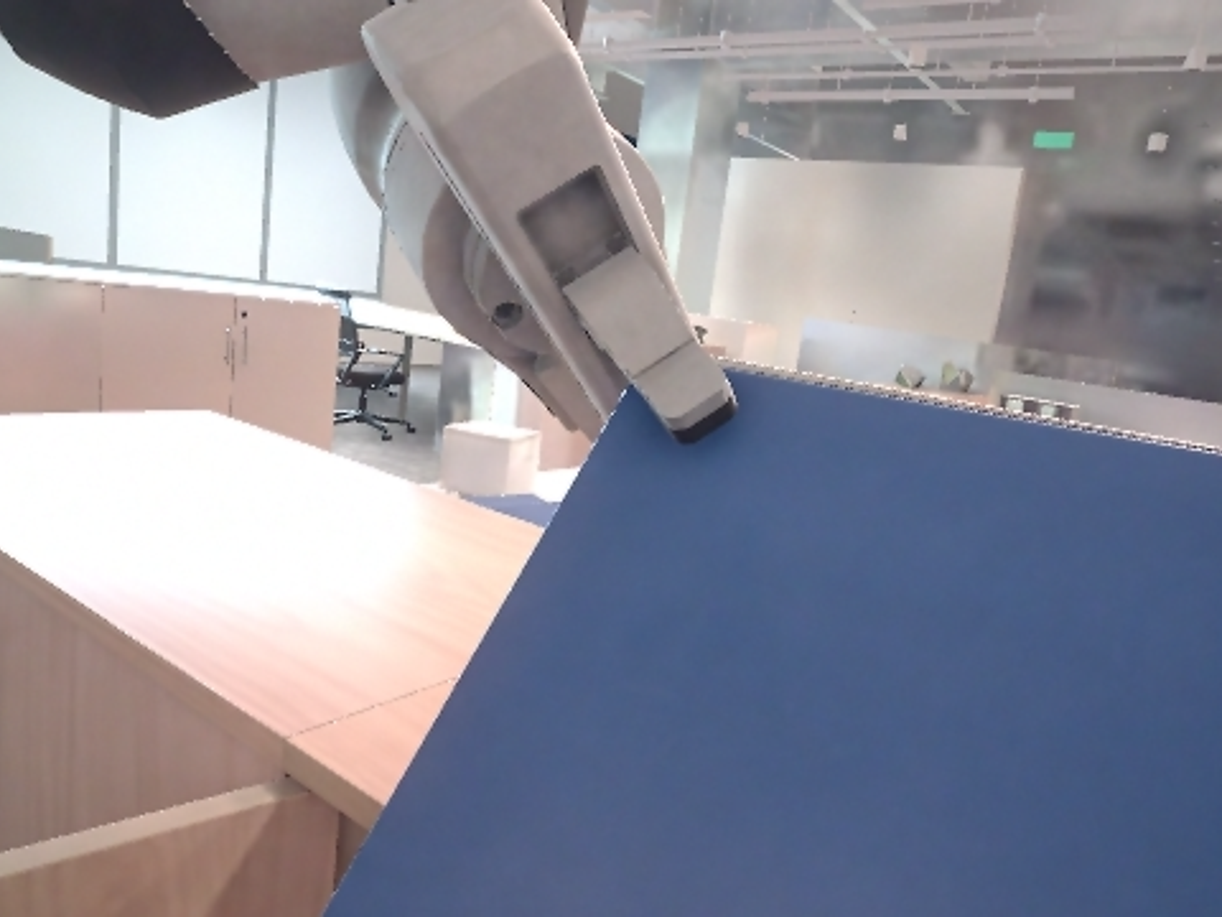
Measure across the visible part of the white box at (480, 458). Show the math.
True size ≈ 17.4 cm
Opposite edges: (441, 455), (536, 463)
Size in pixels = √((536 − 441)² + (463 − 455)²) = 95 px
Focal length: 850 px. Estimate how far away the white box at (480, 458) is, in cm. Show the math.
Distance from the camera = focal length × true size / size in pixels = 850 × 17.4 / 95 = 155.7 cm
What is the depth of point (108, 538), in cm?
69.0
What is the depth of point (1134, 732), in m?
0.14
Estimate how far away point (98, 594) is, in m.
0.58
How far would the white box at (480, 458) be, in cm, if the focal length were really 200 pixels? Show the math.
Distance from the camera = focal length × true size / size in pixels = 200 × 17.4 / 95 = 36.6 cm
